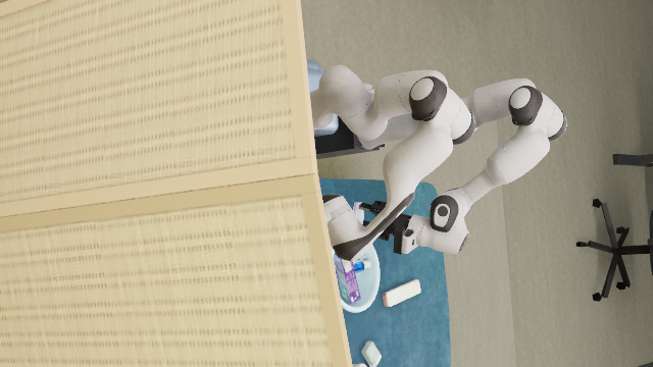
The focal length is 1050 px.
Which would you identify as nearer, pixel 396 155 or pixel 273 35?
pixel 273 35

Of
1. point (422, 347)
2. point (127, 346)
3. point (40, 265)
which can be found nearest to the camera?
point (127, 346)

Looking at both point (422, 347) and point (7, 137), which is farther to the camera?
point (422, 347)

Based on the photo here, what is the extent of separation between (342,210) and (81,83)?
2.519ft

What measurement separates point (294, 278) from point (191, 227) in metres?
0.28

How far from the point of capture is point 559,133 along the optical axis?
312.5cm

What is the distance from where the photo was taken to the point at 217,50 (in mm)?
2047

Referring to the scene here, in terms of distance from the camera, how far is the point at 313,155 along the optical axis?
1.91m

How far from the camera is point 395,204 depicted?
8.796 feet

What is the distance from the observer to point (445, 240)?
3.16 meters

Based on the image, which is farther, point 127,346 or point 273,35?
point 127,346

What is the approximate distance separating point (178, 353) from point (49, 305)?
42.5 cm

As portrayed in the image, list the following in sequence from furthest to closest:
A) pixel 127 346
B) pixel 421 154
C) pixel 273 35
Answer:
pixel 421 154, pixel 127 346, pixel 273 35

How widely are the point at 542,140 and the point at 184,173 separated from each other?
129.5 cm

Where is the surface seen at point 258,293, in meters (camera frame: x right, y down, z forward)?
(-0.131, 0.212, 2.037)

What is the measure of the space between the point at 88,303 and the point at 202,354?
0.36 m

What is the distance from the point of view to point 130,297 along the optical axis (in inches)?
89.61

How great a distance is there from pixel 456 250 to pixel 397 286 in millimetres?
485

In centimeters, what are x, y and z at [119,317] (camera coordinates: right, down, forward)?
(-45.2, 29.4, 230.8)

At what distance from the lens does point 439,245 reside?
3.17 meters

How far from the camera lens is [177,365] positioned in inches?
87.28

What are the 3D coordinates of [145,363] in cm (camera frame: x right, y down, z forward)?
(-39.1, 38.9, 227.9)

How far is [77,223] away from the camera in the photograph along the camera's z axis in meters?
2.35
